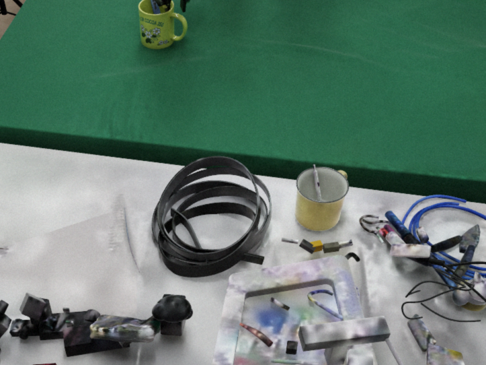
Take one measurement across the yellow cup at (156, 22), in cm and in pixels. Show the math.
Actual size ~ 11.3 cm
Edge pixels: (139, 24), (186, 20)
Size in the image = sqrt((186 - 139)**2 + (24 - 20)**2) = 47 px
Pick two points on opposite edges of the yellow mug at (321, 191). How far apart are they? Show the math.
Actual size ~ 12.1 cm
Edge pixels: (320, 230), (323, 167)
Size in the image = sqrt((323 - 320)**2 + (230 - 167)**2) = 63 px
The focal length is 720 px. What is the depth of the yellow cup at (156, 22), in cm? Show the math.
Distance = focal length * actual size / size in the image = 720 * 11.3 / 47 = 173.1 cm
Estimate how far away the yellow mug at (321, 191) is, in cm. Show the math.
Distance = focal length * actual size / size in the image = 720 * 12.1 / 63 = 138.3 cm
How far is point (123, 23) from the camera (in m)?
1.853
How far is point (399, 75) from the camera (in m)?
1.640
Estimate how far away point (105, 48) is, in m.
1.785
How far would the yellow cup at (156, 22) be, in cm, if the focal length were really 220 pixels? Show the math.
Distance = focal length * actual size / size in the image = 220 * 11.3 / 47 = 52.9 cm
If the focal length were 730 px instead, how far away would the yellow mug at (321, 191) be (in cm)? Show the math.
Distance = focal length * actual size / size in the image = 730 * 12.1 / 63 = 140.2 cm
